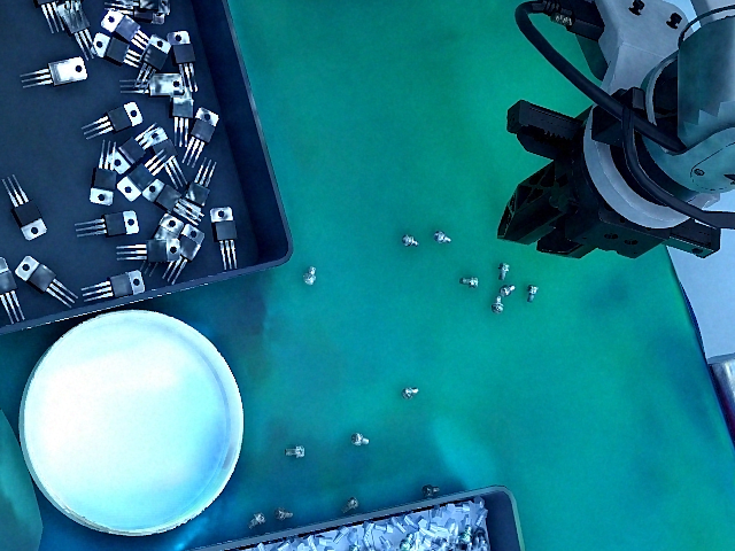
Depth reading at the transistor seen at column 156, row 88? Estimated at 31.0 in.
what depth is point column 647, row 339 at The depth is 34.6 in.
Depth of the white bowl seen at column 136, row 398 from the viewer? 30.2 in.
Camera-to-point column 293, row 153 range? 32.2 in.
distance camera point column 134, row 70 Somewhere near 31.1 in.
How far is the white bowl seen at column 136, row 398 to point column 83, row 506? My estimate is 2.1 in.
How much distance separates the camera from point column 54, row 435? Point column 54, row 435 sits about 29.6 in away.
Checking: how far is point column 701, row 440 from my camera right now? Depth: 34.8 in.
